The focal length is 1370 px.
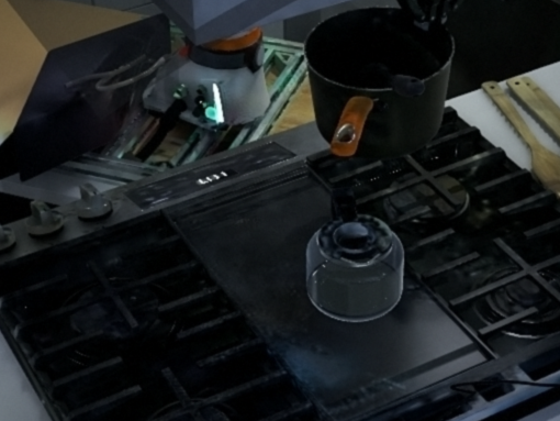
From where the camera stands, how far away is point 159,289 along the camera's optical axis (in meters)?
1.826

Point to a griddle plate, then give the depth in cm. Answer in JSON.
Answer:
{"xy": [348, 375], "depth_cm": 163.6}

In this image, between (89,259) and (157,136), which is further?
(157,136)

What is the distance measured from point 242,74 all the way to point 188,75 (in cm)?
9.5

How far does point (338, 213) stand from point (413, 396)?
0.259 m

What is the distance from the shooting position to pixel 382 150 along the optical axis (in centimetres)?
174.4

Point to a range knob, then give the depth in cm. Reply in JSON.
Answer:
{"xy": [43, 223], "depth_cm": 188.3}

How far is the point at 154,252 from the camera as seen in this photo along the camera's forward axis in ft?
6.209

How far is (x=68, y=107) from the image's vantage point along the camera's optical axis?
2235 mm

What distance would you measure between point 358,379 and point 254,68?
2.753 ft

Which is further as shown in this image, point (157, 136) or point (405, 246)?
point (157, 136)

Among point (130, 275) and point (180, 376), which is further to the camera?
point (130, 275)

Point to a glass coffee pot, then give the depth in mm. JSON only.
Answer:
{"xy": [364, 270], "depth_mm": 1660}

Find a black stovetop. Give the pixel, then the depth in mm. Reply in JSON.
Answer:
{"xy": [478, 159], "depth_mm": 1962}

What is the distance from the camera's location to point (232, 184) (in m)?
1.937

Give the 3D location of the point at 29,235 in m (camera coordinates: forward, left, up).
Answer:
(1.908, 0.351, -0.035)

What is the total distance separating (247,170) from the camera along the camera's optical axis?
2.001 m

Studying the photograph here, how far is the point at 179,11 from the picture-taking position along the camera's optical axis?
3.333 feet

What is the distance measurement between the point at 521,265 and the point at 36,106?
0.874 m

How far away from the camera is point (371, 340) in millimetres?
1683

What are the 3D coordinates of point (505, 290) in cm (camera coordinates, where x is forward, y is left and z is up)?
(179.4, -29.4, -10.5)
